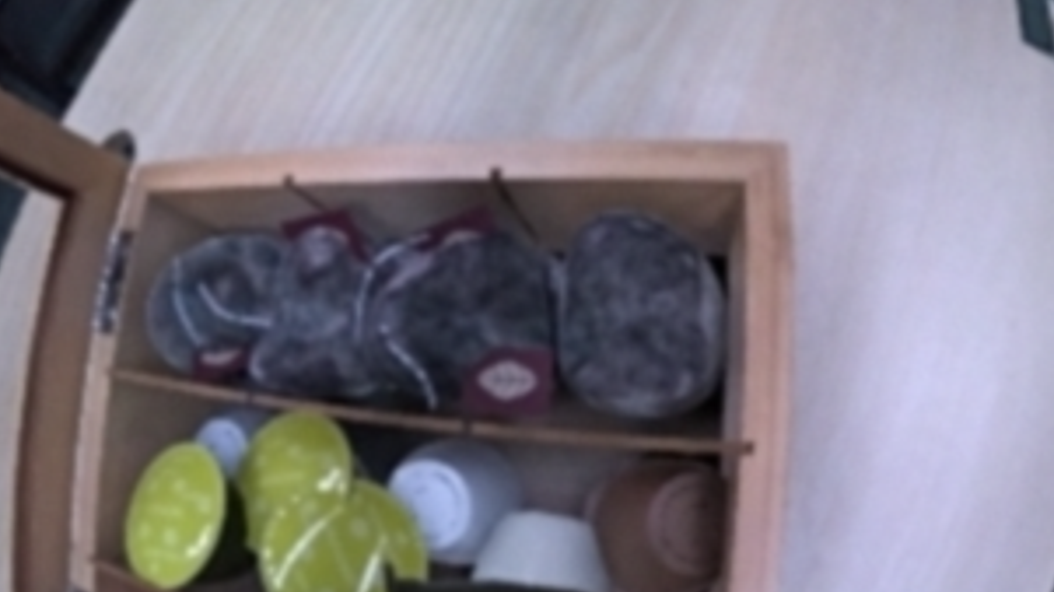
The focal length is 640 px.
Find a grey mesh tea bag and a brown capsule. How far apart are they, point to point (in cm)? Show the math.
Grey mesh tea bag: pixel (649, 327), depth: about 17.7 cm
Brown capsule: pixel (642, 534), depth: about 16.1 cm
Gap across the image: about 5.5 cm
Depth gap = 17.7 - 16.1 = 1.6 cm
Straight-line distance = sqrt(gap across the image^2 + depth gap^2) = sqrt(5.5^2 + 1.6^2) = 5.7 cm
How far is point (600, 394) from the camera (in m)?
0.182
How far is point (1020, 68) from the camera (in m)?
0.223
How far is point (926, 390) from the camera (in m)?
0.202
